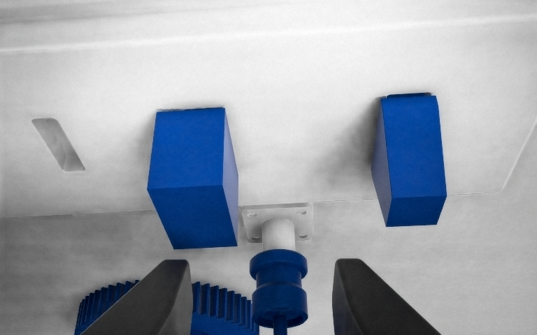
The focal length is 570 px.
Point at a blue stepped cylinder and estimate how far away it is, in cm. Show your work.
Position in the image: (287, 302)
Edges: (253, 292), (305, 291)
Apparent span = √((305 − 253)² + (292 − 291)²) = 52 px
Actual span ≈ 1.2 cm
Distance from the camera = focal length × actual span / apparent span = 570 × 1.2 / 52 = 13.2 cm
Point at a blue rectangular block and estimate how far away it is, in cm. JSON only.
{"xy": [403, 142], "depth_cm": 9.4}
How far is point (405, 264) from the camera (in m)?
0.171
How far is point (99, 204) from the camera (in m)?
0.125
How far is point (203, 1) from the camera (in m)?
0.090
